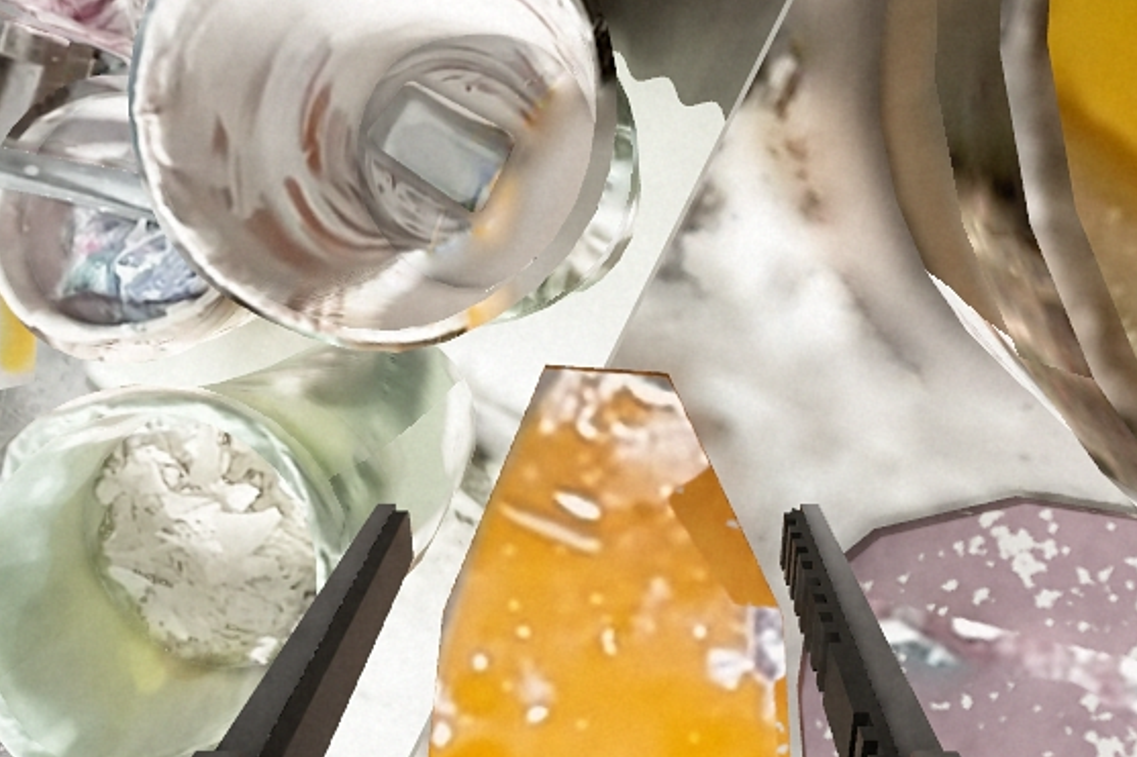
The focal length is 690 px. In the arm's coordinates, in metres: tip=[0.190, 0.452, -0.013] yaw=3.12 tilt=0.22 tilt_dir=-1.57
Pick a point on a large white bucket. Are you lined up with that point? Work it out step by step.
Large white bucket: pixel (254, 188)
Spot straight below the gripper: (601, 505)
Offset right in the image: about -0.242 m
Offset up in the image: about 0.090 m
Image right, in the arm's axes = (cos(yaw), sin(yaw)) = (cos(3.12), sin(3.12)) = (-1.000, 0.022)
Image up, in the arm's axes = (-sin(yaw), cos(yaw)) = (-0.022, -1.000)
Move = offset right * image right + offset up * image up = -0.242 * (-1.000, 0.022) + 0.090 * (-0.022, -1.000) = (0.240, -0.095) m
Target = tip + move = (0.190, 0.452) + (0.240, -0.095) = (0.430, 0.357) m
Length of the move = sqrt(0.240^2 + (-0.095)^2) = 0.258 m
Lined up (within 0.02 m)? 0.258 >= 0.02, so no
